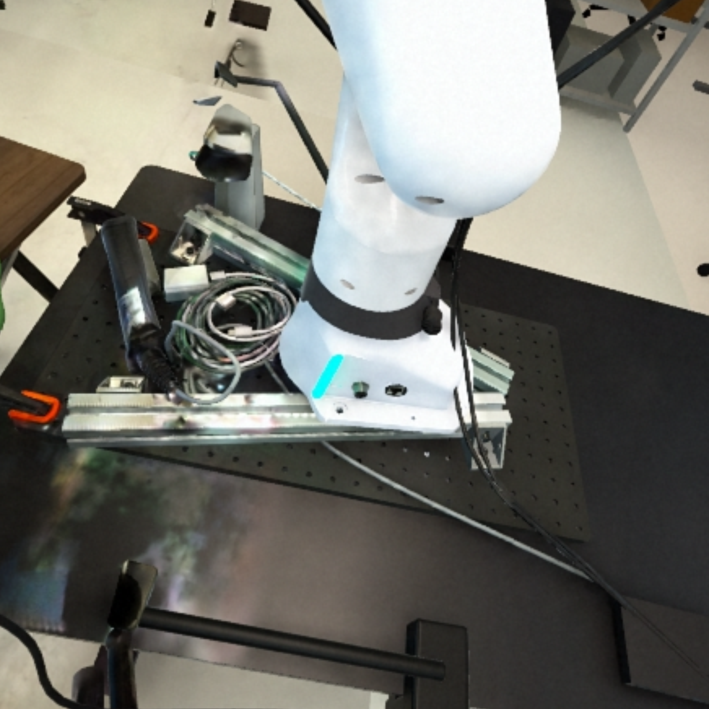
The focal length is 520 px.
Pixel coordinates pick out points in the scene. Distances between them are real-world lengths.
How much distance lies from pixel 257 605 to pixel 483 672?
0.22 metres

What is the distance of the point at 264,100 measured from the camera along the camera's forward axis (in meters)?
2.19

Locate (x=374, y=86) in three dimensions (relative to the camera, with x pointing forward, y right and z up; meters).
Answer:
(0.256, 0.010, 0.134)

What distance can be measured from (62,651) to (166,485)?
0.76 metres

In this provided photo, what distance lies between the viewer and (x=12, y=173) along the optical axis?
730 mm

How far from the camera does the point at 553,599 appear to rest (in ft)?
1.79

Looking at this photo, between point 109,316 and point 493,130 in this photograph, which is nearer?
point 493,130

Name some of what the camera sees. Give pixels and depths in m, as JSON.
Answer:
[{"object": "light grey gadget", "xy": [234, 195], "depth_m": 0.702}, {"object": "white charger", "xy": [194, 282], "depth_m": 0.631}]

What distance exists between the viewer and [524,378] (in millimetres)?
689

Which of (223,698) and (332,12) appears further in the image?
(223,698)

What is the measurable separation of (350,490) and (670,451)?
444mm

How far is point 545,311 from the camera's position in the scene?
2.590 feet

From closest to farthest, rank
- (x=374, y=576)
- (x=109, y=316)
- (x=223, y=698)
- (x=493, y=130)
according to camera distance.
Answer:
(x=493, y=130)
(x=374, y=576)
(x=109, y=316)
(x=223, y=698)

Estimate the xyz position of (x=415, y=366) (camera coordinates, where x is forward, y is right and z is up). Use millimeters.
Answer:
(504, 59, -11)

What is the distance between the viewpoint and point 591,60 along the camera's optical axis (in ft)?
1.01

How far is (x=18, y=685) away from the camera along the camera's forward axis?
0.99m

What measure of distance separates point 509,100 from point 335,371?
0.32 meters

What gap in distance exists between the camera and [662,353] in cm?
79.4
